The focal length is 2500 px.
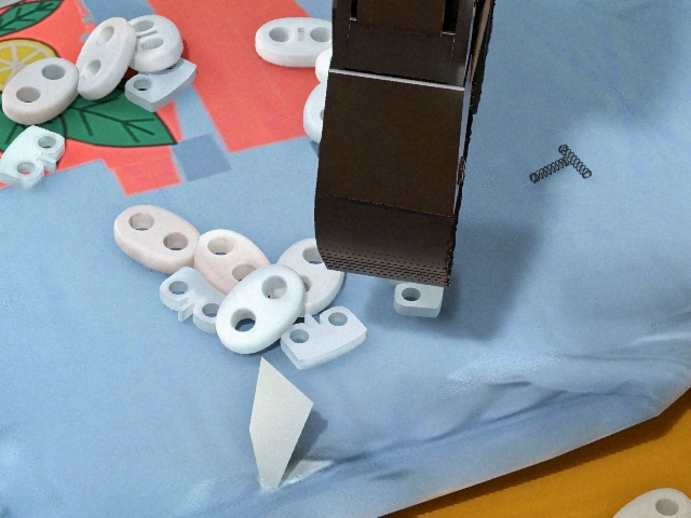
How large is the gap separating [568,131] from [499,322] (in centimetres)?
6.9

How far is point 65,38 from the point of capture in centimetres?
62.6

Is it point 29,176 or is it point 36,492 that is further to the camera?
point 29,176

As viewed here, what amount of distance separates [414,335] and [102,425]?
7.3cm

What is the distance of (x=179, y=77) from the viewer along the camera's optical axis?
613 millimetres

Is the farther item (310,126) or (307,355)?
(310,126)

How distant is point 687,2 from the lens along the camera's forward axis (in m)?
0.647

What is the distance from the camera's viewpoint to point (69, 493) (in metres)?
0.521

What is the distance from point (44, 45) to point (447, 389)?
0.488 ft

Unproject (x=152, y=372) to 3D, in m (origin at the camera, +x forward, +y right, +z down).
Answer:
(0.547, -0.042, 0.025)

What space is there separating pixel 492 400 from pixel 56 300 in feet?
0.331

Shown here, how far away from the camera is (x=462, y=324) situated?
561 millimetres

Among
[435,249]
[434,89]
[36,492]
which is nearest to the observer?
[434,89]

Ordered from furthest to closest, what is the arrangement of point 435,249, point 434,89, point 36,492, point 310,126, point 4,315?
point 310,126
point 4,315
point 36,492
point 435,249
point 434,89

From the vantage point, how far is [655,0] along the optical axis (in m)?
0.647

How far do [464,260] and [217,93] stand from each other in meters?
0.081

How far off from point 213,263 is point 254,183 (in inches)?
1.34

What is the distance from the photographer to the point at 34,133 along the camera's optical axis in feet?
1.954

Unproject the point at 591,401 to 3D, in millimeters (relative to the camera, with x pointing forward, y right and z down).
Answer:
(535, 53, 31)

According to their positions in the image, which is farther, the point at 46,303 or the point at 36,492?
the point at 46,303

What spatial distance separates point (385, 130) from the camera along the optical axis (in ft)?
1.516

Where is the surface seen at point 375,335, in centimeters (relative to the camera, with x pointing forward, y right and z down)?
(55.7, 0.7, 1.7)

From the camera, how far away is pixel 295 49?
24.37 inches
